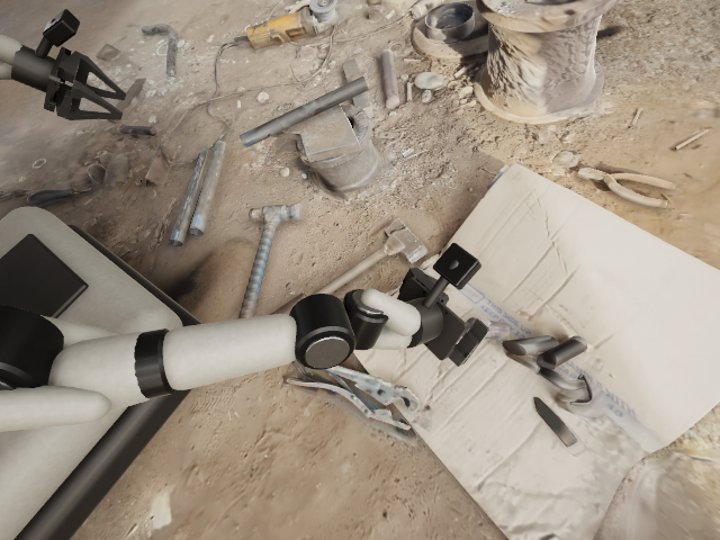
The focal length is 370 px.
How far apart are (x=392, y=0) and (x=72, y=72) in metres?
0.853

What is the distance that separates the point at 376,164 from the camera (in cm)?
78.5

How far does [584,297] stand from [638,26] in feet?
2.375

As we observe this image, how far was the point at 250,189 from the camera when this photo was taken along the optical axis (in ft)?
2.789

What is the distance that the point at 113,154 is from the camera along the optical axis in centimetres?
106.6

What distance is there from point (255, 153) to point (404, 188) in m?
0.401

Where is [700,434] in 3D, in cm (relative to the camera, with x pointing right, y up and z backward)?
(41.6, -20.2, -44.8)

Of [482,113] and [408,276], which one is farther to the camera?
[482,113]

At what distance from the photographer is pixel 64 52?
61.4 cm

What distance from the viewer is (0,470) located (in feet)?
1.318

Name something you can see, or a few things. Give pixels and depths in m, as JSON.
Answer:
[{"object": "short dark metal bar", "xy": [548, 359], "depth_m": 0.503}, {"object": "curved dark grey bracket", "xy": [570, 385], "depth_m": 0.486}, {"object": "pliers", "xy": [611, 178], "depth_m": 0.628}, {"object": "dark metal pipe", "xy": [352, 91], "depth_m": 0.722}, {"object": "yellow angle grinder", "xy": [299, 28], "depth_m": 1.096}]

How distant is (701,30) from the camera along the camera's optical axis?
2.528 feet

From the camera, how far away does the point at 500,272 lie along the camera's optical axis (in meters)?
0.587

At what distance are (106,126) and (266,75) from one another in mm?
539

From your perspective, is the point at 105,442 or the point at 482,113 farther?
the point at 482,113

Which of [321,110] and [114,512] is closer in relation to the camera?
[114,512]

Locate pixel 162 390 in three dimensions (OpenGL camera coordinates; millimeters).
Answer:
(-183, -112, -338)

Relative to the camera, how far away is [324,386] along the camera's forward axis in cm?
57.0
